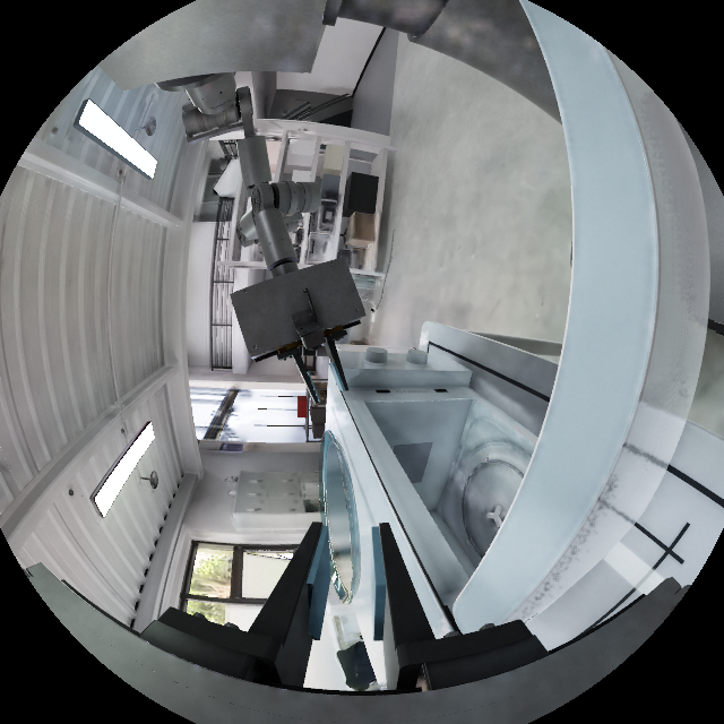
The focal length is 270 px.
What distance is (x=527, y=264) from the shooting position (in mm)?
1164

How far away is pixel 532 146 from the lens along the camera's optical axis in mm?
958

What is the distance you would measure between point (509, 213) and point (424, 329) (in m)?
1.163

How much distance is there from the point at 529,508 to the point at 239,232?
0.662 metres

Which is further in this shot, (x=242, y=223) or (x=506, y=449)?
(x=242, y=223)

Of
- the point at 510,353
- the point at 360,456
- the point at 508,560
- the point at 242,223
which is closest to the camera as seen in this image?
the point at 508,560

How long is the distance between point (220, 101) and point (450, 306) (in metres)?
1.833

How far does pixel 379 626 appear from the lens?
5.5 centimetres

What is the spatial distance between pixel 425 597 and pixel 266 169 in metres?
0.705

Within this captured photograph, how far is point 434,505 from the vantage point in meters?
0.496

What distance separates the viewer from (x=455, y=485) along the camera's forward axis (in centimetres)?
45.3

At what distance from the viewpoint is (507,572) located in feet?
0.245

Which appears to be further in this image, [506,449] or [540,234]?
[540,234]

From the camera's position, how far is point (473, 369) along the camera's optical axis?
48.8 centimetres

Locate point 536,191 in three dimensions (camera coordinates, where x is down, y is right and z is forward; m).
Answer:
(-0.877, 0.900, 1.019)

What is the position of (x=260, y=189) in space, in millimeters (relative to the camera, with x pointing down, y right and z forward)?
(-234, -137, 304)

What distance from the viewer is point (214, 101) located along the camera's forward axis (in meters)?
0.284

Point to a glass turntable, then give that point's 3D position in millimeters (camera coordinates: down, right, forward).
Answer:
(341,502), at (172, -26, 305)
